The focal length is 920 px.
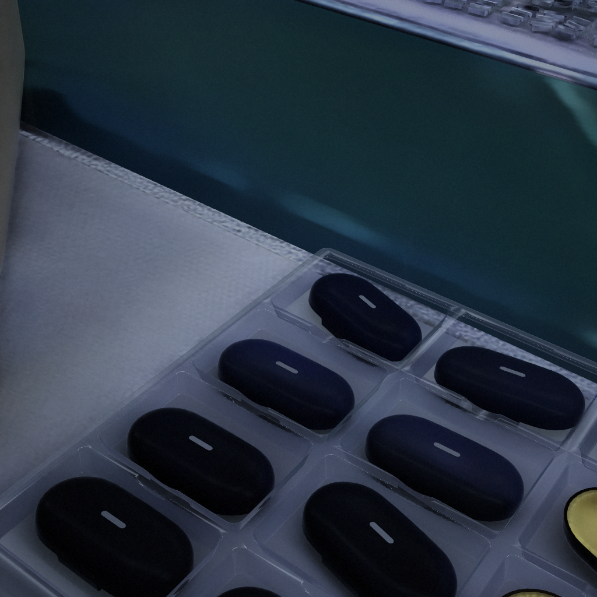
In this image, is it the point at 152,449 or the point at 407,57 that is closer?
the point at 152,449

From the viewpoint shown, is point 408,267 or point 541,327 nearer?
point 541,327

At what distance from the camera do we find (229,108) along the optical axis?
0.807m

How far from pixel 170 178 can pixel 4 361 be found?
229 millimetres

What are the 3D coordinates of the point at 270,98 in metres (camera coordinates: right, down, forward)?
(-0.025, -0.180, 0.826)

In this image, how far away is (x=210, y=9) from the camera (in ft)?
3.269

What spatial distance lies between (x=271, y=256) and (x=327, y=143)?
0.173 metres

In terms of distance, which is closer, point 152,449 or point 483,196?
point 152,449

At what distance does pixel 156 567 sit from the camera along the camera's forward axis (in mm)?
405

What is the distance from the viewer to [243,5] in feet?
3.306

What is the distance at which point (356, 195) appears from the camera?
2.287ft

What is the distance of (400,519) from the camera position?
0.432 meters

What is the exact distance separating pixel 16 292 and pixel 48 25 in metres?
0.461

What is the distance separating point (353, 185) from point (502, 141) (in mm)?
151

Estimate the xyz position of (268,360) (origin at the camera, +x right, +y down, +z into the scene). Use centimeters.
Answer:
(-1.7, 3.5, 51.4)

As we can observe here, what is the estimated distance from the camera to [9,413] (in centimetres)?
50.1

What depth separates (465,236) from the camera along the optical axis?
657 mm
